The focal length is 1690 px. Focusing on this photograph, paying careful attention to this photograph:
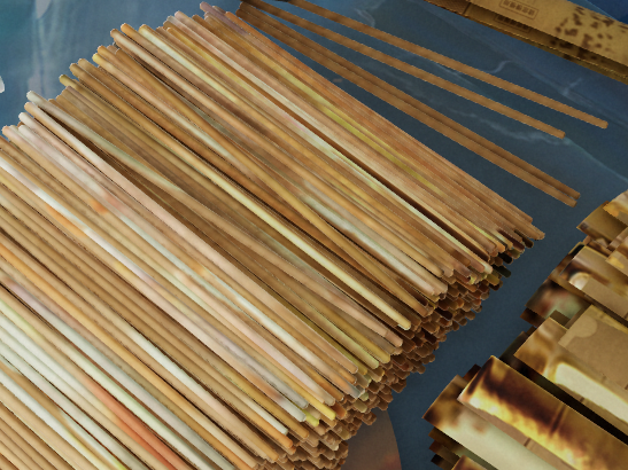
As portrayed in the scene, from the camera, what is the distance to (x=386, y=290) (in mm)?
960

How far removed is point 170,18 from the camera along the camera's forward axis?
1.097 m

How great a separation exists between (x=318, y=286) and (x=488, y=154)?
192 mm

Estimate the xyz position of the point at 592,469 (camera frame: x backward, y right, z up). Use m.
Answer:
(-0.899, 0.147, -0.124)

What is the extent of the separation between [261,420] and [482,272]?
0.167 metres

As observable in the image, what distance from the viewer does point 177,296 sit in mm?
943

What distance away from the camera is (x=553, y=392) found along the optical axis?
0.944m

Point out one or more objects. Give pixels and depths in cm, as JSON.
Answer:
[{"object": "long yellow-brown packet", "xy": [551, 21], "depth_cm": 112.4}, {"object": "tan wooden chopstick", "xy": [421, 107], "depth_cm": 110.1}, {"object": "bamboo chopstick", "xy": [412, 303], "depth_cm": 93.6}]

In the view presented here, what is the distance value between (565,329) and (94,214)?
27.6 centimetres

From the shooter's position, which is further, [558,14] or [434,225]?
[558,14]

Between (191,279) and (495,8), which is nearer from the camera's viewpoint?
(191,279)

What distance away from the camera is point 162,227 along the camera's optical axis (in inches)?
38.07

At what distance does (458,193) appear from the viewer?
41.10 inches

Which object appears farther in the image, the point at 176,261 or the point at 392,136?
the point at 392,136

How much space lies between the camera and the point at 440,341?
981 mm

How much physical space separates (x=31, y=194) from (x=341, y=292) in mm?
193

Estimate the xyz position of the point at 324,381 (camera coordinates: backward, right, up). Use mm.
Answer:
(-911, 6, -79)

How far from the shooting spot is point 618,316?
96.6 centimetres
